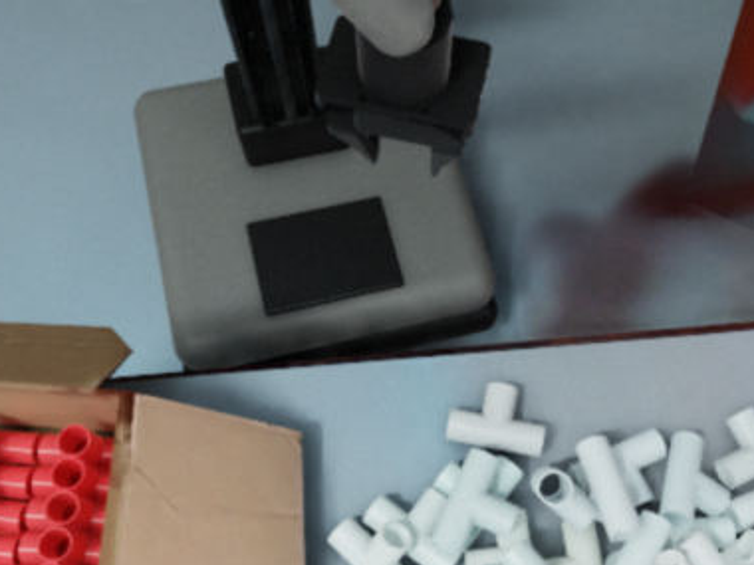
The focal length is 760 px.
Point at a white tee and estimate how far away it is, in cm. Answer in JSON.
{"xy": [473, 429], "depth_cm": 56.9}
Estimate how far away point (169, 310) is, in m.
1.081
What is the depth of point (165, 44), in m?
1.441
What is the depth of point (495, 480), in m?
0.557
